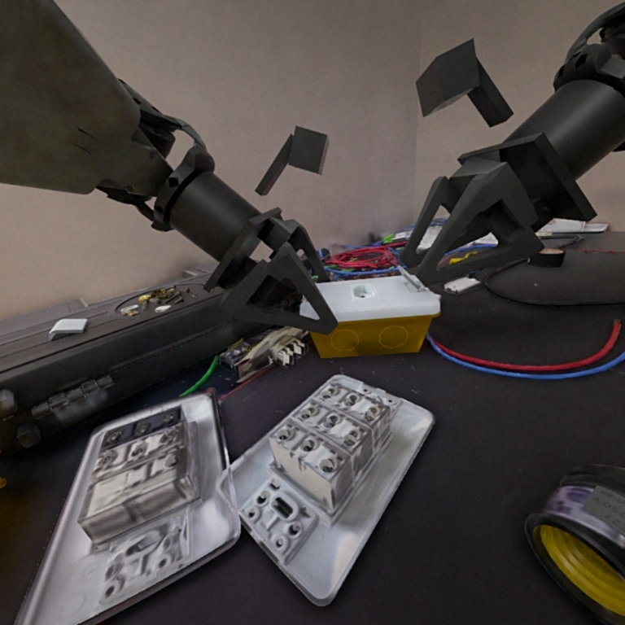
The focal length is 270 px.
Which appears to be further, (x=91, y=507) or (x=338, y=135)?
(x=338, y=135)

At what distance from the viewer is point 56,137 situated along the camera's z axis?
0.142 meters

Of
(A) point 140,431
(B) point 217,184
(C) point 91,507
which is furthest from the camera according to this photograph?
(B) point 217,184

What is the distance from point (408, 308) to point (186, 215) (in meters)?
0.186

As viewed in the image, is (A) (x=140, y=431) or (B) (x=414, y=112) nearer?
(A) (x=140, y=431)

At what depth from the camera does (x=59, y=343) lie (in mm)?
212

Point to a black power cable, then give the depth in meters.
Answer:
(518, 262), 0.429 meters

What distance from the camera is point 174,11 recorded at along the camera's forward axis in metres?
0.336

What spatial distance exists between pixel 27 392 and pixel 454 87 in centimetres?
34.3

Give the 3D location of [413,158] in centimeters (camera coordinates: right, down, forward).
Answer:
(29.0, -44.2, 78.3)

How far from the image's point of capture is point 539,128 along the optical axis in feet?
0.600

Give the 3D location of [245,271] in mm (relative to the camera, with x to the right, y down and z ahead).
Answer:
(-57, -35, 231)

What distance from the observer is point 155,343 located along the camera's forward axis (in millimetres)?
234

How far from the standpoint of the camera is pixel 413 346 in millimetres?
244

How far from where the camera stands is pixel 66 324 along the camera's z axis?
0.751 ft

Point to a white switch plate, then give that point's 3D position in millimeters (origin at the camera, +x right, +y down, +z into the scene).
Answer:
[161, 513], at (-76, 101, 137)

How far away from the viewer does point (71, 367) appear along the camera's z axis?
0.198 m

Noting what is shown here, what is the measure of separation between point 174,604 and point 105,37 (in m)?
0.490

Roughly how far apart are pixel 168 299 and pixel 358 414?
0.727 ft
